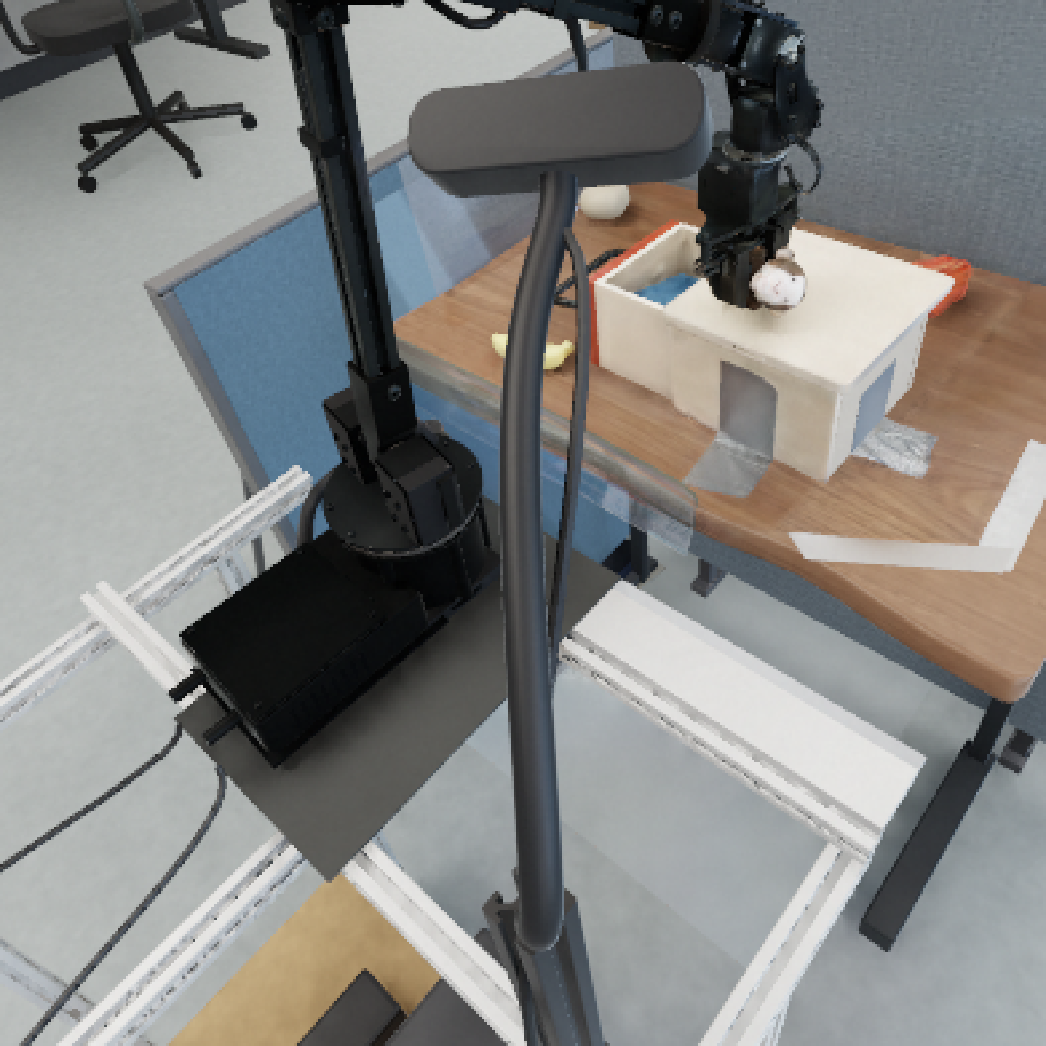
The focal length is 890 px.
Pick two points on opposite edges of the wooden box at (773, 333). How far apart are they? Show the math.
Real span ≈ 20.1 cm
Endpoints: (679, 295), (909, 389)
Span in pixels = √((909 − 679)² + (389 − 295)²) = 248 px
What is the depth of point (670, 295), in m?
0.769
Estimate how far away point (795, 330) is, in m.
0.621
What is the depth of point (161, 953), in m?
0.471
